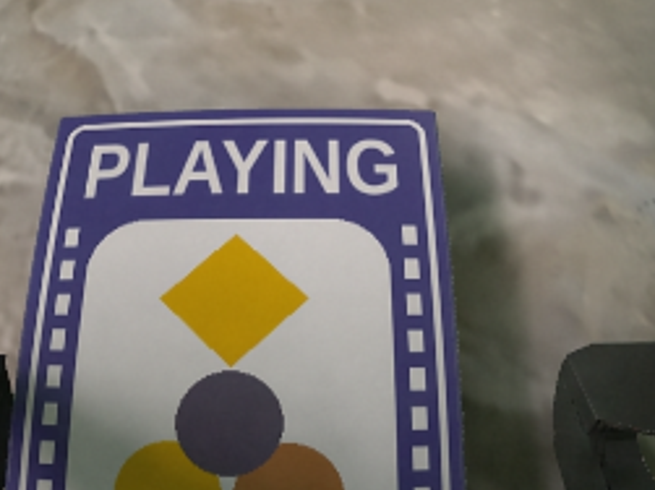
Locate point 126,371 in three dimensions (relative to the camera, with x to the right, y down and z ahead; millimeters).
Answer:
(-26, 16, 86)

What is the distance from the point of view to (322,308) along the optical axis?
0.296 feet

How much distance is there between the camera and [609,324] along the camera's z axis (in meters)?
0.112

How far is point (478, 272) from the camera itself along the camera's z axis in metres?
0.115

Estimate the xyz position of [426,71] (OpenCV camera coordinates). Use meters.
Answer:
(0.020, -0.035, 0.134)

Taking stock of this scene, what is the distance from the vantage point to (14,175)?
0.122 metres

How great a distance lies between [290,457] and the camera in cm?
8.1

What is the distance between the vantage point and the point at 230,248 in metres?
0.094

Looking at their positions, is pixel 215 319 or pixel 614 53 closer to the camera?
pixel 215 319

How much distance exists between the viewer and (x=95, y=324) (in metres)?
0.088

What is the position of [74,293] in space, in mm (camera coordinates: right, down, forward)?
(-35, 6, 90)

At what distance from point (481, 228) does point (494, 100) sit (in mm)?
30

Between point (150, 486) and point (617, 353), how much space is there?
6.1 centimetres

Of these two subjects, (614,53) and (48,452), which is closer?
(48,452)

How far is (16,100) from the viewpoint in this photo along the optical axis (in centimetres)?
13.0

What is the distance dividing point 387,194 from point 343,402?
0.031 m

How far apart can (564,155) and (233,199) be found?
6.8 cm

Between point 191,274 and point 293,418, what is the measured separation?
24 millimetres

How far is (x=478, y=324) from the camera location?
11.1 centimetres
